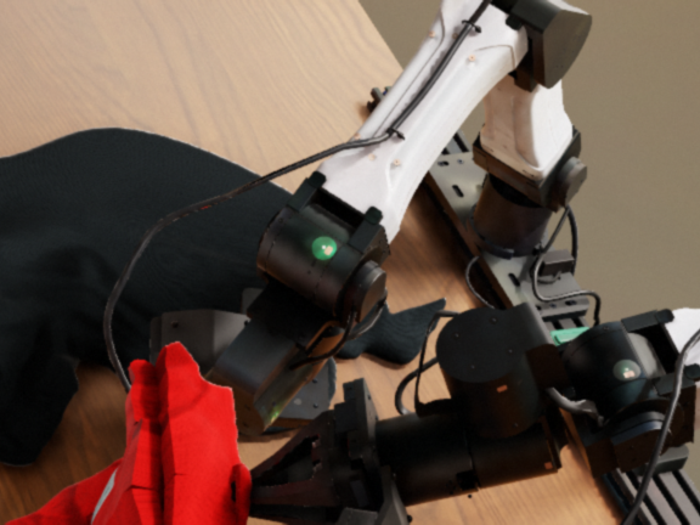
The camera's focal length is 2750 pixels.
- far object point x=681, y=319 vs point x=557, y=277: point x=557, y=277
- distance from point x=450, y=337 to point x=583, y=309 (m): 0.7
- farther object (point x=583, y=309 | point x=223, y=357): point x=583, y=309
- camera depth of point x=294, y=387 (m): 1.9
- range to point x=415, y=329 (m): 2.3
